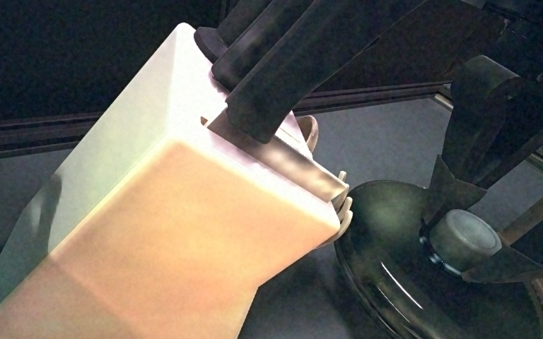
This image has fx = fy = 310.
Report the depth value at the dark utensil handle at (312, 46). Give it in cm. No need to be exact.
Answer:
6 centimeters
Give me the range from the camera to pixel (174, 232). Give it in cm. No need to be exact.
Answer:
9 centimeters
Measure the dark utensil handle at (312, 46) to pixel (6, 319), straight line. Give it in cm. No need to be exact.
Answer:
13 centimeters
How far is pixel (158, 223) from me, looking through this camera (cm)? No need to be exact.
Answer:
9 centimeters
